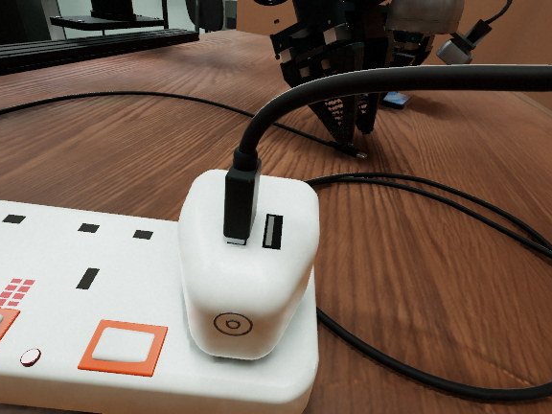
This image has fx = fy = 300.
**What's the length of the vector from the black charging cable near (504, 74) to the white charger plug near (235, 298) (centimetres)?**
7.0

**Is it the spot at pixel (443, 101) or the white charger plug near (235, 298) that's closer to the camera?**
white charger plug near (235, 298)

**Is the camera closer to the large black usb plug near (244, 177) than to the black charging cable near (504, 74)? Write 1 for yes and 0 for no.**
0

**Which one is closer up, the spot at pixel (102, 104) or the spot at pixel (462, 264)?**
spot at pixel (462, 264)

**Estimate how far from the lens the spot at pixel (441, 158) is. In centimetres, please.**
31.0

**How far away does the spot at pixel (494, 146) sit from the point where this was shot (centimetres)?**
36.2

**Need depth of the spot at pixel (160, 170) from the camera. In centimetres, please.**
22.7

**At what distance from the camera does the spot at pixel (519, 386) appear (centimetres)?**
12.3

